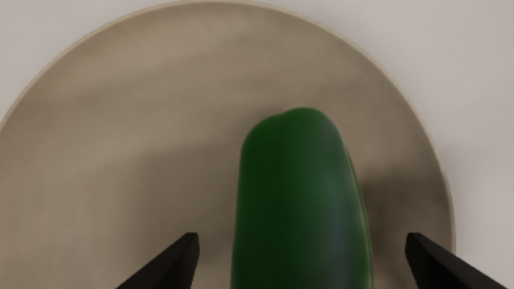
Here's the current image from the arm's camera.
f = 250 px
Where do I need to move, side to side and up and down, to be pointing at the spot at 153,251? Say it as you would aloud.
left seventy-nine millimetres / down thirty-five millimetres

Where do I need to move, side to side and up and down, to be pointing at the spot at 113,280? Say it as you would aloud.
left one hundred one millimetres / down fifty millimetres

